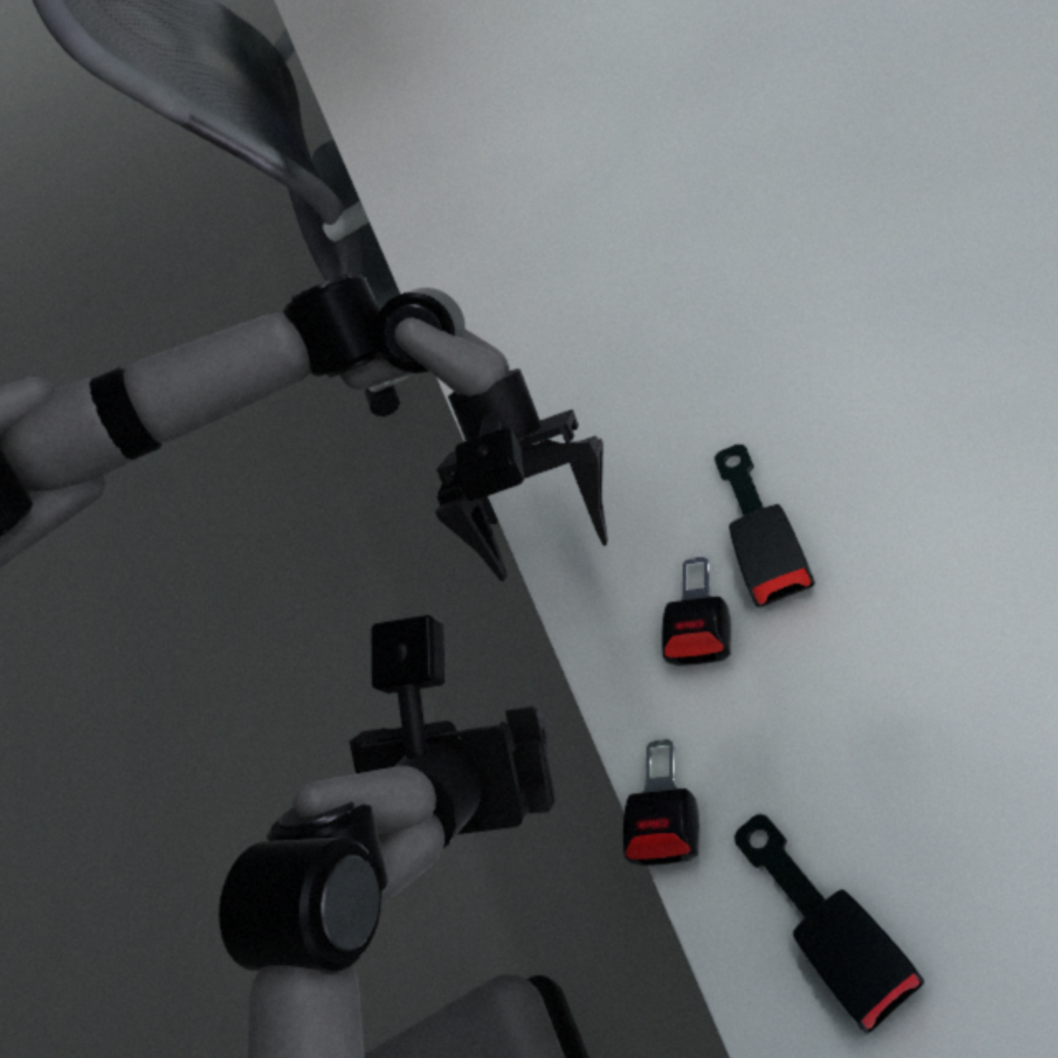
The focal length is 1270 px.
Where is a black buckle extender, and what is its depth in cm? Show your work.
Position in the image: (685, 635)
Edge pixels: (664, 611), (729, 611)
Size in pixels = 729 - 664 = 65 px
Actual size: about 4.9 cm
Depth = focal length * actual size / size in pixels = 1270 * 4.9 / 65 = 95.7 cm
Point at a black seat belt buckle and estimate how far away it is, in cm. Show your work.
Position in the image: (845, 948)
Edge pixels: (746, 821), (895, 1008)
Size in pixels = sqrt((895 - 746)^2 + (1008 - 821)^2) = 239 px
Actual size: about 15.6 cm
Depth = focal length * actual size / size in pixels = 1270 * 15.6 / 239 = 82.9 cm
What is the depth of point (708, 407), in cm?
110.6
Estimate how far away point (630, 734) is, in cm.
94.9
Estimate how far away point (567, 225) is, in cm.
128.9
